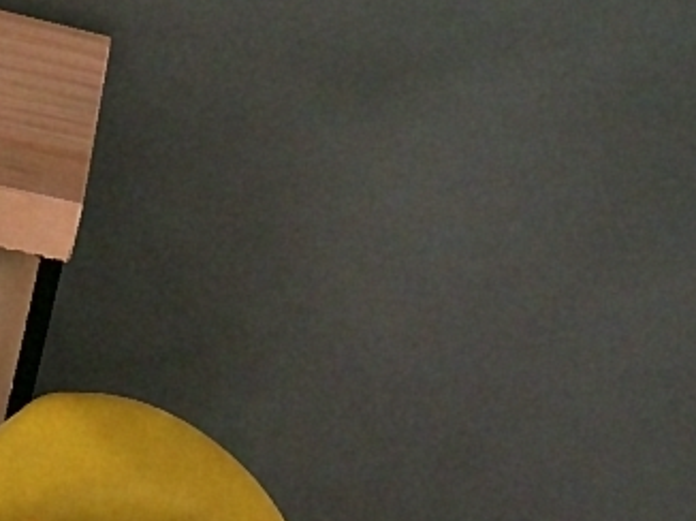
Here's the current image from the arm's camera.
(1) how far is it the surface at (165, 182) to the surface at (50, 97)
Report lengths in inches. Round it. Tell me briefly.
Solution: Measured point to point, the surface at (165, 182) and the surface at (50, 97) are 4 in apart.
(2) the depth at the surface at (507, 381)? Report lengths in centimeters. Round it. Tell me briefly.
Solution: The surface at (507, 381) has a depth from the camera of 45 cm.
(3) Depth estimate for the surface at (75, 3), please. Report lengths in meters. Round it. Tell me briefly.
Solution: Relative to the camera, the surface at (75, 3) sits at a depth of 0.34 m.
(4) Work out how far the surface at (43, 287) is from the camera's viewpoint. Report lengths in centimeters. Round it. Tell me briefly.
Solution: From the lens, the surface at (43, 287) is about 29 cm away.
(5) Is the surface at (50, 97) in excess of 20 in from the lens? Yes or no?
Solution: no
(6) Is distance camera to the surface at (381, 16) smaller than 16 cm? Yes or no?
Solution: no
